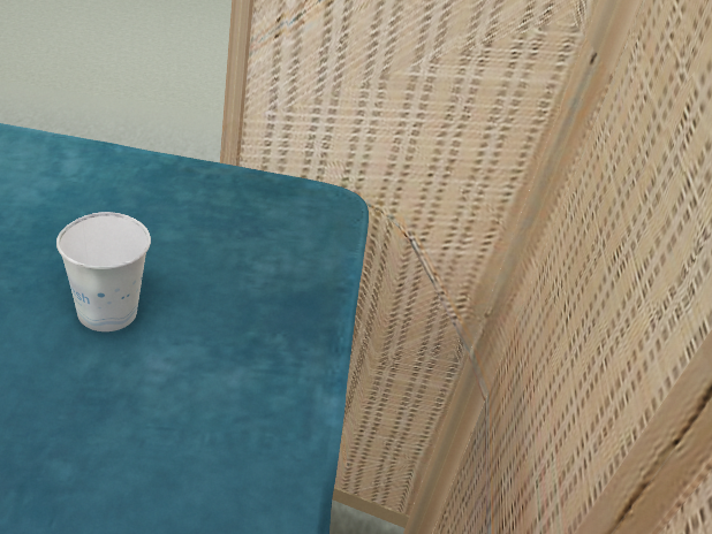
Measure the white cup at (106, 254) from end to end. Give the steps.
True span ≈ 11.1 cm
Endpoints: (94, 212), (128, 324)
Apparent span = √((128 − 94)² + (324 − 212)²) = 117 px
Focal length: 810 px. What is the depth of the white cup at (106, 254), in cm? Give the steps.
Depth = focal length × true span ÷ apparent span = 810 × 11.1 ÷ 117 = 76.8 cm
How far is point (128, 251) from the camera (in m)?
0.789
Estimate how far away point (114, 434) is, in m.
0.689
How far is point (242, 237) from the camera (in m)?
0.915
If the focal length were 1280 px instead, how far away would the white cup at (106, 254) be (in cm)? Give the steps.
Depth = focal length × true span ÷ apparent span = 1280 × 11.1 ÷ 117 = 121.4 cm
